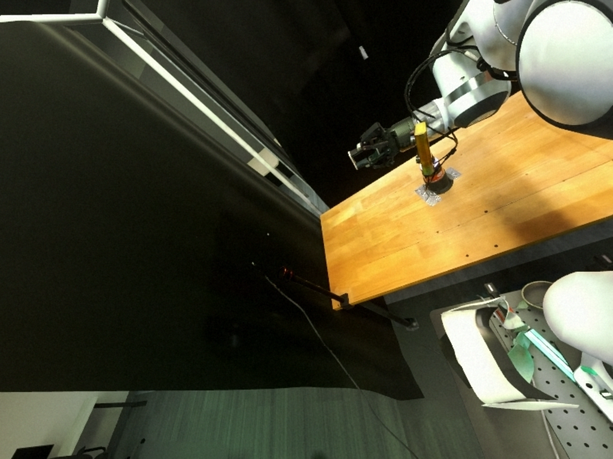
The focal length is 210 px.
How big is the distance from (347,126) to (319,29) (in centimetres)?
43.2

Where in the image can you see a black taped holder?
(431,195)

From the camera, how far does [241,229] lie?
800 mm

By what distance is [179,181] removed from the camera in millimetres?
683

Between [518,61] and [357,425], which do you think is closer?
[518,61]

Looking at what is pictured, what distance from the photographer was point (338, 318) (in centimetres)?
101.8

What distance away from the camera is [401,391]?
1.060 meters

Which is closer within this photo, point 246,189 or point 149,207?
point 149,207

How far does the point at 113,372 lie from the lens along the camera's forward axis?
0.344m

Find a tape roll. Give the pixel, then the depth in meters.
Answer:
[524, 305], 0.552 meters

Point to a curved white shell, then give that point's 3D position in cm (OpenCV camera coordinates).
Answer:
[476,353], at (35.1, 25.7, 42.8)

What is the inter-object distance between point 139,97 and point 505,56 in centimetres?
100.8

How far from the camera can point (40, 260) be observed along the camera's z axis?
14.25 inches

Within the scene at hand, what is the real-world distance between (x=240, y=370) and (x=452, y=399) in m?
1.328

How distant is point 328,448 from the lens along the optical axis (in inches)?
56.88

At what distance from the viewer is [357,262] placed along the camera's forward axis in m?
0.972

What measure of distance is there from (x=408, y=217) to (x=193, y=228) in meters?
0.840

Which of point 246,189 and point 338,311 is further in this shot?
point 338,311

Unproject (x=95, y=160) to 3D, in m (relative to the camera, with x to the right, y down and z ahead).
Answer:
(-0.534, -0.175, 0.523)

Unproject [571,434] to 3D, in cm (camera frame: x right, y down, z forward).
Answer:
(55.0, 42.7, 43.0)
